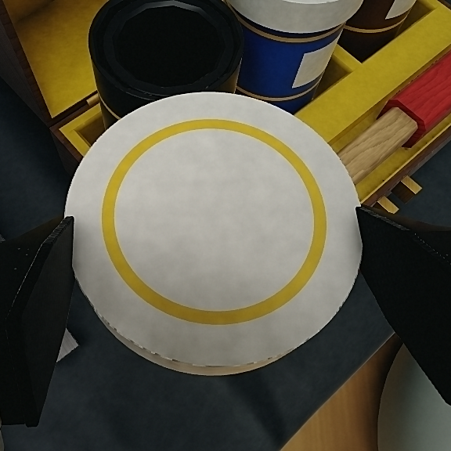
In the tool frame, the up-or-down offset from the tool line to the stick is 0.4 cm up.
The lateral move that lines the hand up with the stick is 13.8 cm right.
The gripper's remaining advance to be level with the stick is 14.1 cm.
